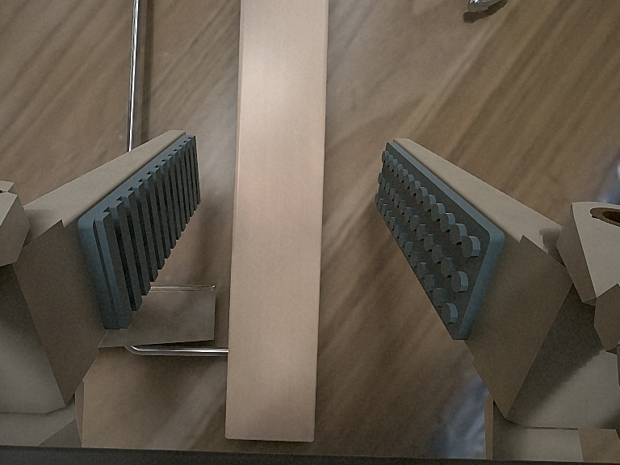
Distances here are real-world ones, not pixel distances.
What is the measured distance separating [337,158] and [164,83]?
0.221 feet

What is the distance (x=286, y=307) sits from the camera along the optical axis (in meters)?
0.108

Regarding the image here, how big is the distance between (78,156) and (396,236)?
0.363 feet

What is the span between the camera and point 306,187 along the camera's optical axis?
11.1cm

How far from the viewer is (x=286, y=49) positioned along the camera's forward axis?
4.42 inches

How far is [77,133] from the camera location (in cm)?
11.7

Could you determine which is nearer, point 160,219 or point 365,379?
point 160,219

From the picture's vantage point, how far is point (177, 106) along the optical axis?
0.397 ft

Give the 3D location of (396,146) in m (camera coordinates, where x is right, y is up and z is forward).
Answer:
(0.022, 0.022, 0.091)

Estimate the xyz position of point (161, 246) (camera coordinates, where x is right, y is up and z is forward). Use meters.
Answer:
(-0.029, -0.003, 0.067)

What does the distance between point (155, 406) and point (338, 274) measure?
0.077 metres

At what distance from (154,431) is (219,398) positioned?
0.081ft

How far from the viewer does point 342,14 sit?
0.420 ft

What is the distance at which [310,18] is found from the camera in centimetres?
11.4

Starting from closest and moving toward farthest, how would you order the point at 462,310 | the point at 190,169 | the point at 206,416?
the point at 462,310 < the point at 190,169 < the point at 206,416

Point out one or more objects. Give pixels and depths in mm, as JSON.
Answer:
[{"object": "wooden hanger bar", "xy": [268, 215], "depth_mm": 109}]

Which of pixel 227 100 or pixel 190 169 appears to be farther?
pixel 227 100

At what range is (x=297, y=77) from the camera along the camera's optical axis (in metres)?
0.112
